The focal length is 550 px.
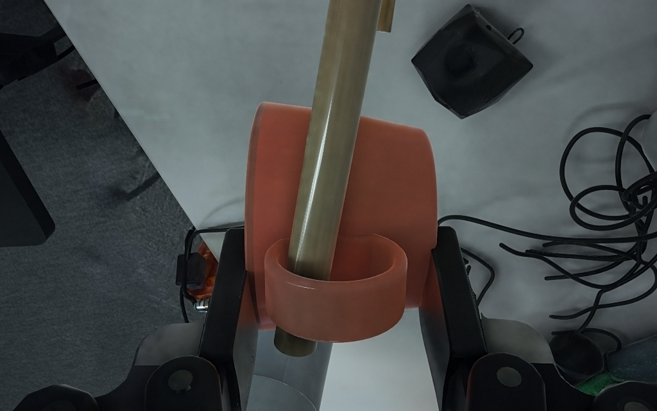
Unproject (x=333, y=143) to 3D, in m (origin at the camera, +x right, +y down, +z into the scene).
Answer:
(0.001, -0.011, 0.096)

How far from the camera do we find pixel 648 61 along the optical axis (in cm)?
39.5

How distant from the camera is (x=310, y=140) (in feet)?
0.321

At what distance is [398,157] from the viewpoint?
12.0 centimetres

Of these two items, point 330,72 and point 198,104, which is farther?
point 198,104

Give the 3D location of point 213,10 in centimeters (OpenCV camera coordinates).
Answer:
(-8.8, -15.0, 42.3)

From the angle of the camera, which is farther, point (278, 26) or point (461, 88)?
point (278, 26)

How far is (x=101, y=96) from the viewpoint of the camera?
136.3cm

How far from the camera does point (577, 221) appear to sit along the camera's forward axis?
38.2cm

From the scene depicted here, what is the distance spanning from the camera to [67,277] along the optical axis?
181.1 cm

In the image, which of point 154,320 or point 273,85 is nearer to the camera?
point 273,85

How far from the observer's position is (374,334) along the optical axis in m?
0.099

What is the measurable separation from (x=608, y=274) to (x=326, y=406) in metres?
0.392

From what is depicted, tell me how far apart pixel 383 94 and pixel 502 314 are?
0.276 meters

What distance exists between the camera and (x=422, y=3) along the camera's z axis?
1.297ft

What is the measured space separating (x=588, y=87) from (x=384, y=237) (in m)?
0.365

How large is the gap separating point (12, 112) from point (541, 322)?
1.406 m
